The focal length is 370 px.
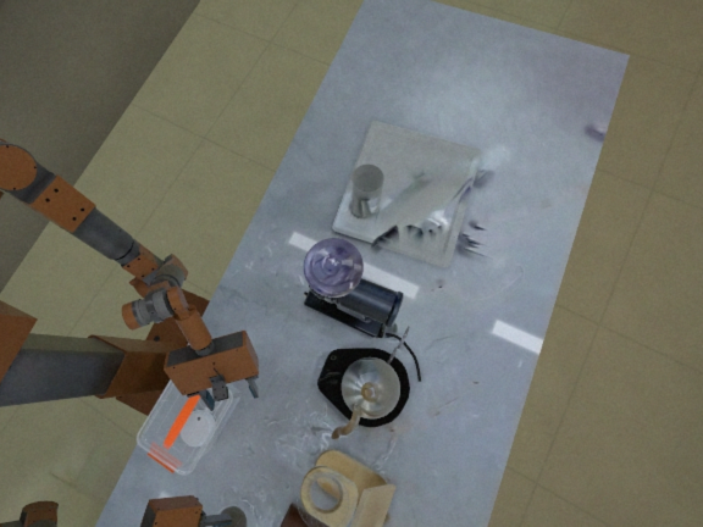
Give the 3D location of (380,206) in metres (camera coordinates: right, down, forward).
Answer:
(0.086, -0.172, 1.118)

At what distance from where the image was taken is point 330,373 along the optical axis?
97.4 cm

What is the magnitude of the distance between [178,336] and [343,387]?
1071mm

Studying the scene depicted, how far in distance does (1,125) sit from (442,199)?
211.6 centimetres

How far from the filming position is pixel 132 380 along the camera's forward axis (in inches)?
41.51

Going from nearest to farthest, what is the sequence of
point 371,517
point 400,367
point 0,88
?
point 371,517
point 400,367
point 0,88

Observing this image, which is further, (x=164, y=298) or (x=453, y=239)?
(x=453, y=239)

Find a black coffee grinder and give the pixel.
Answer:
(367, 310)

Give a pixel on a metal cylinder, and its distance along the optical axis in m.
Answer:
[363, 199], 1.009 m

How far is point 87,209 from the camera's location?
0.645 meters

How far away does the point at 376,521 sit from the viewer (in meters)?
0.853

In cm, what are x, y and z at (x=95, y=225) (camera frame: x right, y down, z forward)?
(-48.5, -7.3, 66.5)

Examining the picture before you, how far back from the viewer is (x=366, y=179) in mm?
1069

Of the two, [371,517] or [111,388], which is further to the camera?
[111,388]

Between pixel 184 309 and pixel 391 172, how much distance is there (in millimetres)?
769

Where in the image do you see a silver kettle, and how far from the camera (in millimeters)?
(387, 367), 904 millimeters

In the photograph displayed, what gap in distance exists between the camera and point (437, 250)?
107.7cm

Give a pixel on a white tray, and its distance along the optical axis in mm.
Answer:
(422,199), 1119 mm

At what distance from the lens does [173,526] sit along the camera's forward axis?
62.7cm

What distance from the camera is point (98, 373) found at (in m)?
0.914

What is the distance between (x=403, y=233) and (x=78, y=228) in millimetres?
795

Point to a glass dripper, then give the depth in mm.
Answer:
(333, 508), 759 mm
